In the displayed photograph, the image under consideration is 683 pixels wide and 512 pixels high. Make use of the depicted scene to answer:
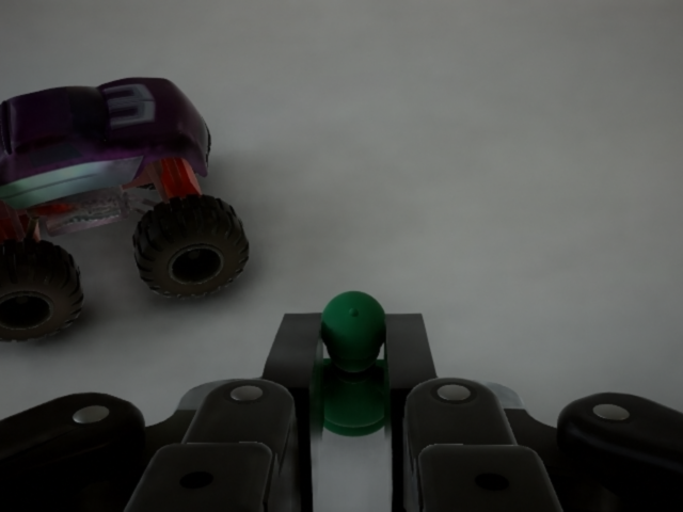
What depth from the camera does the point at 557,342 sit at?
0.620ft

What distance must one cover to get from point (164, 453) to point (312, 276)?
0.430 feet

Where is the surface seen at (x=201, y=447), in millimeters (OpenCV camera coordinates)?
(-13, 18, 74)

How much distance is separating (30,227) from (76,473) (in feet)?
0.357

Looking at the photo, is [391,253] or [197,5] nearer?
[391,253]

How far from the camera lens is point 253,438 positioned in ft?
0.281

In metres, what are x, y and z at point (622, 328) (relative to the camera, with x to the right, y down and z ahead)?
(0.070, 0.018, 0.191)

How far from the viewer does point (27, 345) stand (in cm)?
19.2

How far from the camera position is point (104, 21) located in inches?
10.92

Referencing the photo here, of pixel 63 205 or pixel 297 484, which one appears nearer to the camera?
pixel 297 484

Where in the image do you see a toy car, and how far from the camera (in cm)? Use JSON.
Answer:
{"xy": [63, 175], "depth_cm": 17.4}

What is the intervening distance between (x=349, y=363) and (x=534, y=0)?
0.637 ft

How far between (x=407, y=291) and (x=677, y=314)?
68 mm

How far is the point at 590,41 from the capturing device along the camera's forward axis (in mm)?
265

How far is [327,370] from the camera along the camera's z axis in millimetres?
144

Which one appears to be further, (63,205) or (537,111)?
(537,111)

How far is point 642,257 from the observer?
20.5cm

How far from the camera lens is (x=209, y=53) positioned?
0.868 ft
